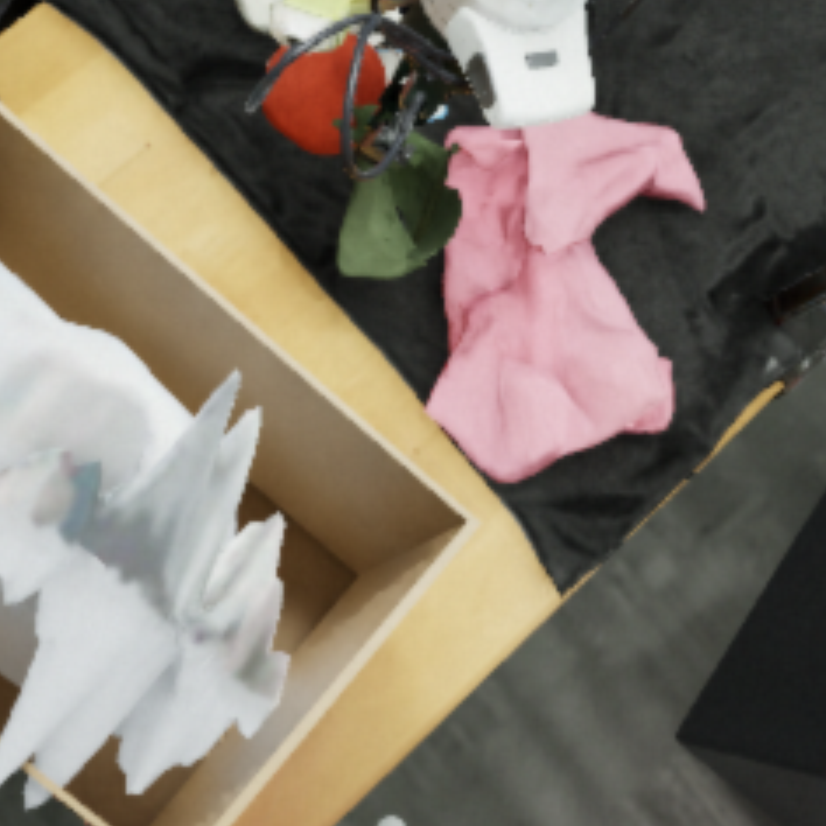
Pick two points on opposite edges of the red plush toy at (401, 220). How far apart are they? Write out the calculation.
True size ~ 9.8 cm
Edge pixels: (384, 279), (425, 140)
Size in the image = sqrt((425 - 384)**2 + (279 - 140)**2) = 145 px
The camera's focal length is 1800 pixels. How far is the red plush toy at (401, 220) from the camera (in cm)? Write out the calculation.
Distance = focal length * true size / size in the image = 1800 * 9.8 / 145 = 121.7 cm
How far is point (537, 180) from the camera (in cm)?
133.5
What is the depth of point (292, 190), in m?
1.34
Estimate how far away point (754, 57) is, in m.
1.44
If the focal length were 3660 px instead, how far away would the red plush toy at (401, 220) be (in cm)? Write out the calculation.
Distance = focal length * true size / size in the image = 3660 * 9.8 / 145 = 247.4 cm
